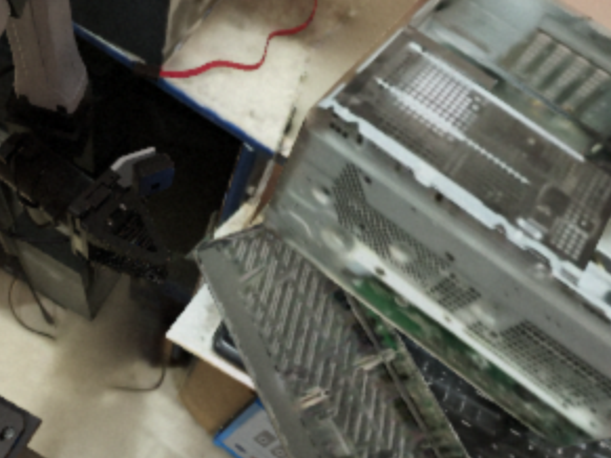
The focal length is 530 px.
Question: Given point (389, 164) and point (49, 253), return the one closer to the camera.
Answer: point (389, 164)

Question: Say whether point (339, 448) sits closer to the lens than point (101, 82) does. Reply YES or NO.
Answer: YES

Question: How far into the scene is point (414, 427), counting from the camera, in inches?
Answer: 20.9 in

Question: Who's closer to the camera, point (395, 400) or point (106, 143)?
Answer: point (395, 400)

